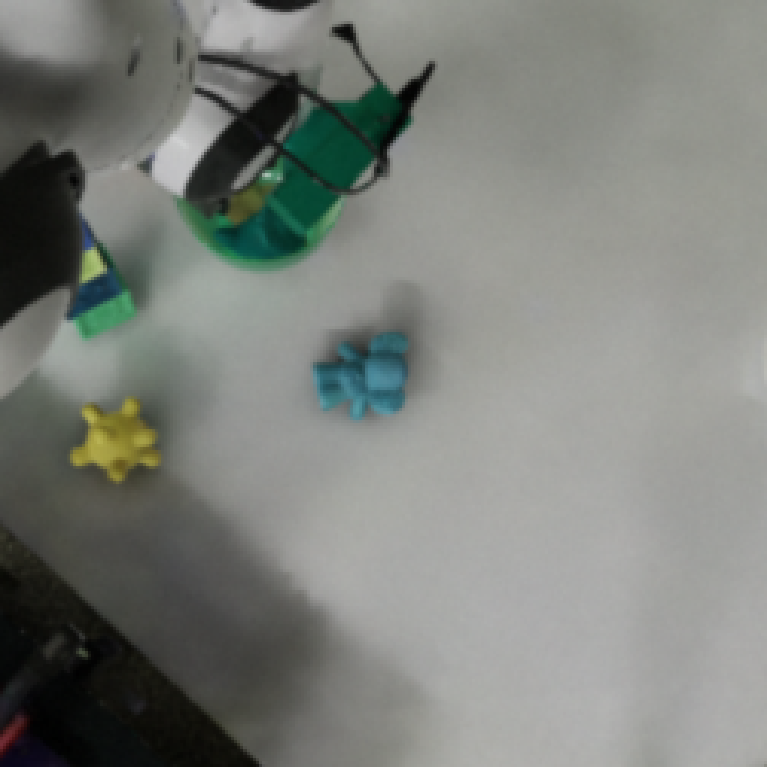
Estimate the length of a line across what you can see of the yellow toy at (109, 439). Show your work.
Physical size ~ 6.3 cm
Endpoints: (82, 444), (154, 433)
Apparent size = sqrt((154 - 82)**2 + (444 - 433)**2) = 73 px
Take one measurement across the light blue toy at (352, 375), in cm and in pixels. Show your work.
Physical size ~ 8.1 cm
Endpoints: (314, 375), (407, 375)
Apparent size = 407 - 314 = 93 px
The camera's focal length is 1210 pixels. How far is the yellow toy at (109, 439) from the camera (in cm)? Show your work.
Depth = focal length * physical size / apparent size = 1210 * 6.3 / 73 = 104.4 cm
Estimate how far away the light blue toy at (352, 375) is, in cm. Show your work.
Depth = focal length * physical size / apparent size = 1210 * 8.1 / 93 = 105.4 cm
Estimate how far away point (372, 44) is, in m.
1.212
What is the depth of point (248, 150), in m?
0.771
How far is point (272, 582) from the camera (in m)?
1.016
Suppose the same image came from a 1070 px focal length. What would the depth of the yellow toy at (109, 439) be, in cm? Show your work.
Depth = focal length * physical size / apparent size = 1070 * 6.3 / 73 = 92.3 cm
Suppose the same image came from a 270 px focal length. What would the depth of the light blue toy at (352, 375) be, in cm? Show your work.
Depth = focal length * physical size / apparent size = 270 * 8.1 / 93 = 23.5 cm
